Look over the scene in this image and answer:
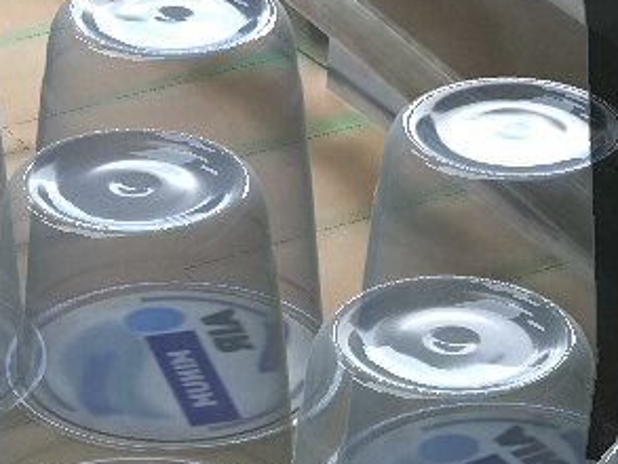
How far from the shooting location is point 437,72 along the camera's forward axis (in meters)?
0.848

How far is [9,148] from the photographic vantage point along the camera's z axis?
0.877 meters

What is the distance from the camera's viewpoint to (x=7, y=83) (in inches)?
35.65

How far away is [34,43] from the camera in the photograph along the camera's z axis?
924 mm

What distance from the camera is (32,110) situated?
0.893 metres

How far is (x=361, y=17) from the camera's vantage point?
86.8 cm
